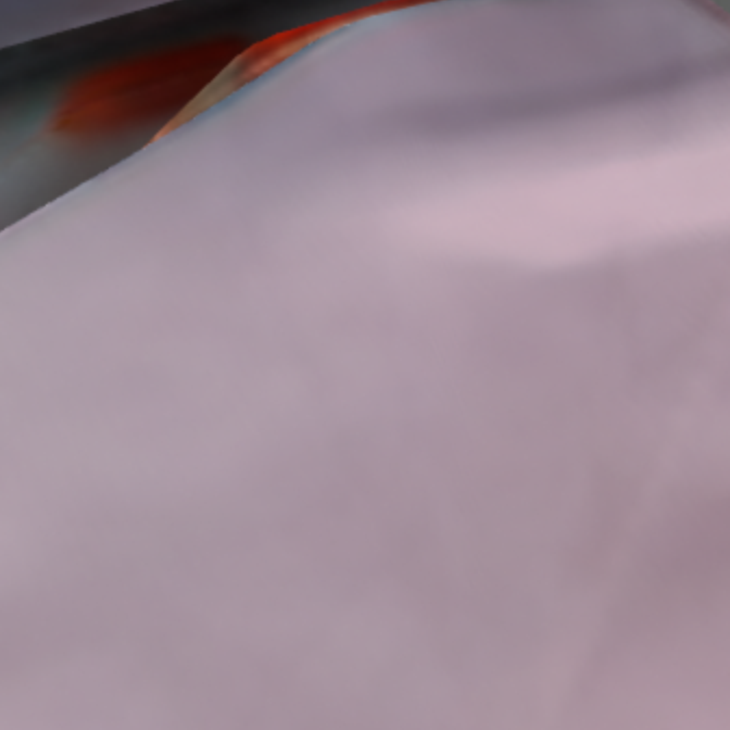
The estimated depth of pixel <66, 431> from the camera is 31.6 centimetres.
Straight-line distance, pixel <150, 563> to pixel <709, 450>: 5.5 centimetres.
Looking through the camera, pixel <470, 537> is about 30.9 centimetres away.
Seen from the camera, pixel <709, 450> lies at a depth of 31.5 centimetres.
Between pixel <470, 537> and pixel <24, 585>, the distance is 4.2 centimetres.
